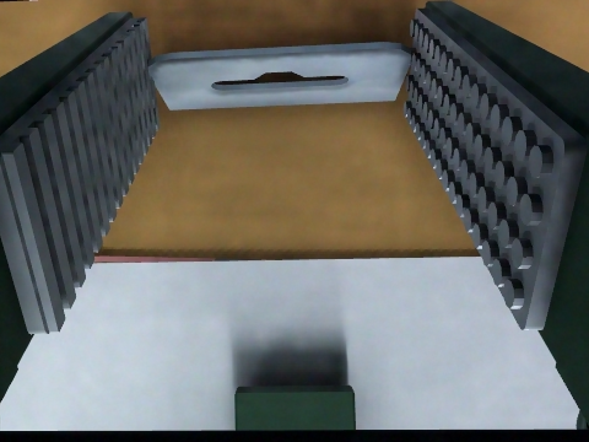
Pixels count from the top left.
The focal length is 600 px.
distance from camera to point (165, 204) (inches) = 5
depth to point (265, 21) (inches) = 5
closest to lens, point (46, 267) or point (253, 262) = point (46, 267)
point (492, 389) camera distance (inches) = 5
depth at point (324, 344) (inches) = 5
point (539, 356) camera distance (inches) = 5
